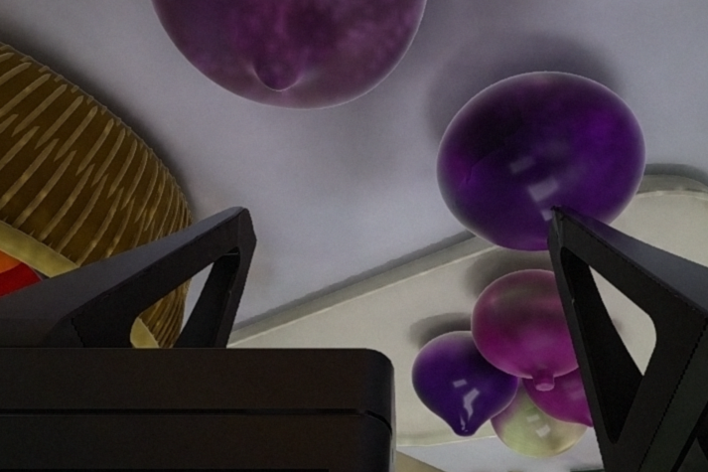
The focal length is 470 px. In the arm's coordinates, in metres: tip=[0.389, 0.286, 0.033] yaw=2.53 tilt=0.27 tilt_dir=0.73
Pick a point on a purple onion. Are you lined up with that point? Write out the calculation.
Purple onion: at (529, 123)
Where the gripper would land: (416, 73)
Gap right in the picture: about 0.040 m
Gap up in the picture: about 0.012 m, ignoring height (the point only appears below the landing spot because of the viewpoint)
Picture right, in the arm's axes = (cos(yaw), sin(yaw)) = (cos(2.53), sin(2.53)) = (-0.819, 0.574)
Picture up, in the arm's axes = (-sin(yaw), cos(yaw)) = (-0.574, -0.819)
Move = gap right * picture right + gap up * picture up = 0.040 * (-0.819, 0.574) + 0.012 * (-0.574, -0.819) = (-0.040, 0.013) m
Target = tip + move = (0.389, 0.286) + (-0.040, 0.013) = (0.349, 0.299) m
Length of the move = sqrt((-0.040)^2 + 0.013^2) = 0.042 m
Lined up (within 0.02 m)? 0.042 >= 0.02, so no
